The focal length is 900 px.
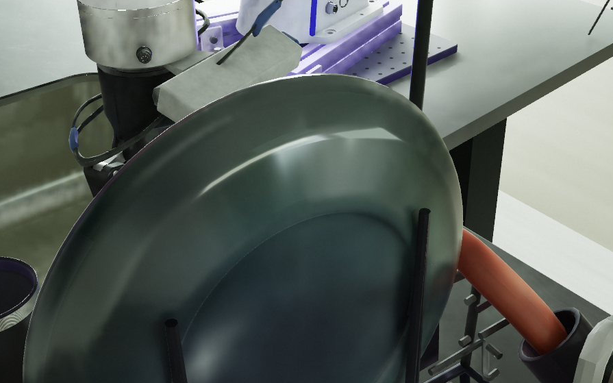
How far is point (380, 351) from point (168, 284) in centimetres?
12.7

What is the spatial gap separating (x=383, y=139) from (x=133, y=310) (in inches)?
4.51

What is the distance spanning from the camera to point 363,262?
36.6 cm

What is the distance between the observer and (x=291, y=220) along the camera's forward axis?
32.6 centimetres

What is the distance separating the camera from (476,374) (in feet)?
1.739

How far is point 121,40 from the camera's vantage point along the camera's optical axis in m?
0.656

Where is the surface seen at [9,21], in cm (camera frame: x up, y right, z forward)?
(22.0, -38.4, 116.3)

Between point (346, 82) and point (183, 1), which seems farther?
point (183, 1)

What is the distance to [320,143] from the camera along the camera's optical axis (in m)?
0.327

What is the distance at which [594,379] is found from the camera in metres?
0.316

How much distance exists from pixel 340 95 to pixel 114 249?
0.330 ft

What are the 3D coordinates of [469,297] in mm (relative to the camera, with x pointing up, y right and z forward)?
(-56, 87, 477)

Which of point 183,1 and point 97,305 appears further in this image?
point 183,1

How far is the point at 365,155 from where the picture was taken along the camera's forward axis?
13.44 inches

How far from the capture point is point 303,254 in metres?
0.343

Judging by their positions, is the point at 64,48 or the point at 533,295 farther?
the point at 64,48

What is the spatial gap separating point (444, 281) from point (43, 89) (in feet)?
2.341
